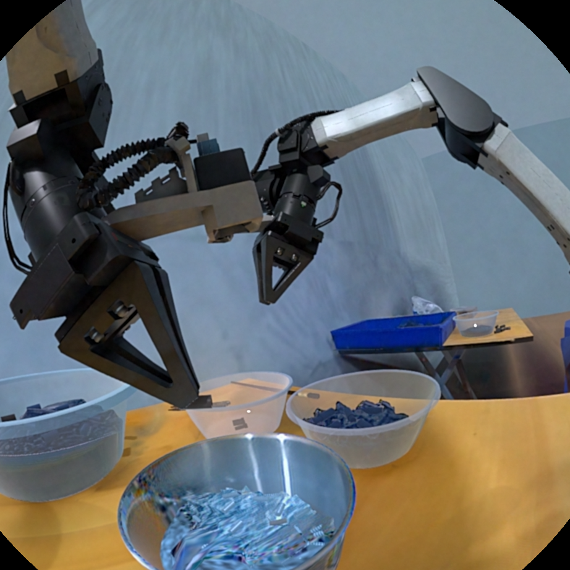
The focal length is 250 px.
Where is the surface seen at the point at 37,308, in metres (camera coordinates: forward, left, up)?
(0.070, 0.106, -0.008)

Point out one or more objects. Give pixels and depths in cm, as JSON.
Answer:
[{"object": "blue crate", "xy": [378, 333], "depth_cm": 63.9}]

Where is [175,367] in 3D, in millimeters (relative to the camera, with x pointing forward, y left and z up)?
(120, 58, -43)

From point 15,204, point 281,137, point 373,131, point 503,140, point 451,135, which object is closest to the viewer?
point 15,204

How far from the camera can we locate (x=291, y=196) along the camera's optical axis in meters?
0.33

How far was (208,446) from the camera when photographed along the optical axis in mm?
150

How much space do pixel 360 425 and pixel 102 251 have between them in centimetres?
23.2

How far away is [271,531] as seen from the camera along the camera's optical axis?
9.9cm

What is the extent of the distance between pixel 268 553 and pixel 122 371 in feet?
0.41

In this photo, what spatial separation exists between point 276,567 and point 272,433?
9.5 cm

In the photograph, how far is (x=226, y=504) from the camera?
124 millimetres

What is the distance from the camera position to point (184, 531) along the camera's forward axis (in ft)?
0.30

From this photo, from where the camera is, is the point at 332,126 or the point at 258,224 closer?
the point at 258,224

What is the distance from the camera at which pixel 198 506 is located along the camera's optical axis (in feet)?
0.39

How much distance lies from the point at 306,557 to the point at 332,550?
0.04 metres

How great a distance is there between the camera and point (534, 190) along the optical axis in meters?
0.17

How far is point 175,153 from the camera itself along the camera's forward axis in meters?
0.12
